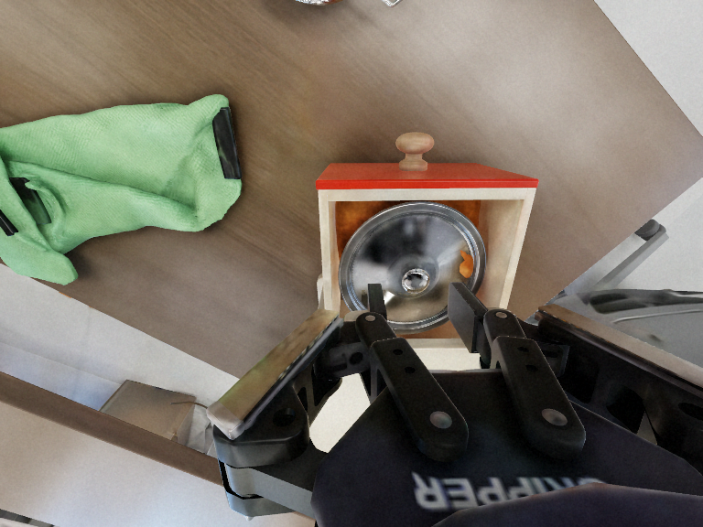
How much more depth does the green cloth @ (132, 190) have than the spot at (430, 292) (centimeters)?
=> 3.4 cm
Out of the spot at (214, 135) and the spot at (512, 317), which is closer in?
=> the spot at (512, 317)
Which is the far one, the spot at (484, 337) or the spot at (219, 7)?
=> the spot at (219, 7)
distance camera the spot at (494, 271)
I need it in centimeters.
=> 18.8 cm
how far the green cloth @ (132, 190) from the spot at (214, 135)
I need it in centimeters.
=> 8.3 cm
